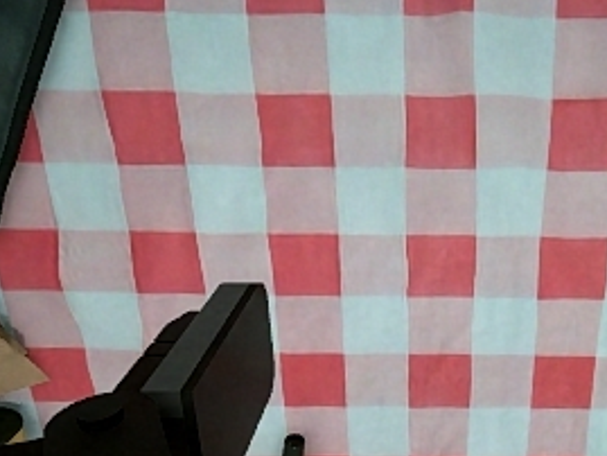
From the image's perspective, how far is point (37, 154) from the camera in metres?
0.437

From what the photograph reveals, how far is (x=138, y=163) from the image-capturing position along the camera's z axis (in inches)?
16.83

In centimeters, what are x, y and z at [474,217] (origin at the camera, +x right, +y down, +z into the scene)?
(10.0, -0.6, 40.2)

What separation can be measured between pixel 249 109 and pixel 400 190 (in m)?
0.094

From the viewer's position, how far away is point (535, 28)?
35.9cm

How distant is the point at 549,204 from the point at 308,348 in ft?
0.580

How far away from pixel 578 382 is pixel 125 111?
316 mm

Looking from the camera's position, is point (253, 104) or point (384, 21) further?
point (253, 104)

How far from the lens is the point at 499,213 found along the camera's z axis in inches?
15.64

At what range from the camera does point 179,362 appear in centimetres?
10.0

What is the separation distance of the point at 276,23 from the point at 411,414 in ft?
0.839

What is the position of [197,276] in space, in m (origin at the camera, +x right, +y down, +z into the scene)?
(-0.061, 0.030, 0.449)

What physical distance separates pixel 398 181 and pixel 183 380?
1.044 ft

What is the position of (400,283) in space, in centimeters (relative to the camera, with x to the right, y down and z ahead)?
(6.0, 3.4, 42.7)

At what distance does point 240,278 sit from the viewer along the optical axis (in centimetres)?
44.4

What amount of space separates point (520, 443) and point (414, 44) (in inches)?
10.63

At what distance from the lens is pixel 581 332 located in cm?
41.5

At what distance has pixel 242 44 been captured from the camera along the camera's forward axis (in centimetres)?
39.2

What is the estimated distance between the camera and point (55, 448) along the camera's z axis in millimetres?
82
